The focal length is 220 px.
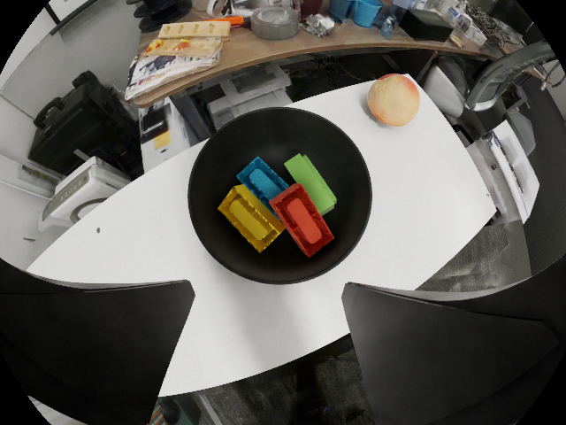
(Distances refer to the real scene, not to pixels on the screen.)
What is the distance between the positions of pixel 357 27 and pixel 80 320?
0.710 m

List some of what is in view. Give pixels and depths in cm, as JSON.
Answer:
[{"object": "red building block", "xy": [301, 214], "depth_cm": 19.5}, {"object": "yellow building block", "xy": [240, 199], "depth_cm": 21.2}, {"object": "peach", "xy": [396, 103], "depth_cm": 21.4}, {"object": "duct tape roll", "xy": [277, 17], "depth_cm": 39.9}]

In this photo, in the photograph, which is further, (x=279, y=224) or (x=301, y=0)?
(x=301, y=0)

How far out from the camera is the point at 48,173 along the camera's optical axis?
616 millimetres

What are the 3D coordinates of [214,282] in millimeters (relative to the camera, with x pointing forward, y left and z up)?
(230, 78, -79)

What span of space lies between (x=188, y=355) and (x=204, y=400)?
3.361ft

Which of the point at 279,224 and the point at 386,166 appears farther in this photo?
the point at 386,166

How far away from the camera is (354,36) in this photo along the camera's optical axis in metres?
0.407

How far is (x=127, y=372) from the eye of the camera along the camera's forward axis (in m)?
0.041

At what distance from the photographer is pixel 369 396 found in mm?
55

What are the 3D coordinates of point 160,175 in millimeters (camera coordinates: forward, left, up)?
(254, 163, 49)

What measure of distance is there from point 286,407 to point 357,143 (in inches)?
46.96

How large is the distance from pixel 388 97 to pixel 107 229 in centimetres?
41.4

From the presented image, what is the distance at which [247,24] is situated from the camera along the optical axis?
0.413 meters

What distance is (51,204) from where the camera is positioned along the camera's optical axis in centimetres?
58.0

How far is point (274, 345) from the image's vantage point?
0.711ft

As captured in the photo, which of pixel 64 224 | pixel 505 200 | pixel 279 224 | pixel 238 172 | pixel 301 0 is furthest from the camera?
pixel 64 224

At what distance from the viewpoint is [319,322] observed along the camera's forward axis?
0.222m
